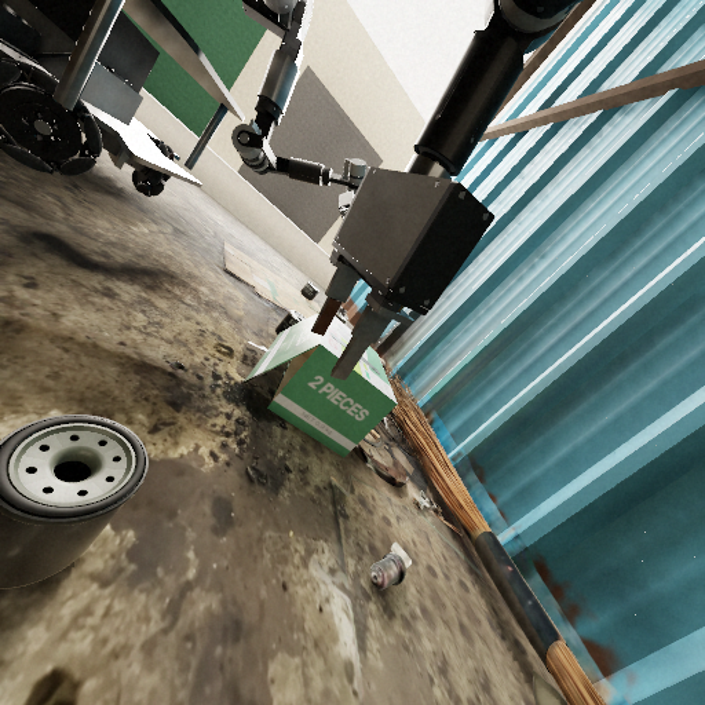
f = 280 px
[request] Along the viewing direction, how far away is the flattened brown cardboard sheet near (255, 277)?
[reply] 36.2 inches
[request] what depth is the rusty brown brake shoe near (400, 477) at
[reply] 21.5 inches
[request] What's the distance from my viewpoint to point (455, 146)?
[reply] 8.1 inches
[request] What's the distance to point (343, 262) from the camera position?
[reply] 11.5 inches
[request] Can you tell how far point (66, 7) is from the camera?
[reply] 17.1 inches
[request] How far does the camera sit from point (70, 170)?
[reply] 18.1 inches
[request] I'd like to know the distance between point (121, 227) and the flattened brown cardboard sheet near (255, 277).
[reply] 15.7 inches
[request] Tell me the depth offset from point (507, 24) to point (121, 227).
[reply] 14.0 inches
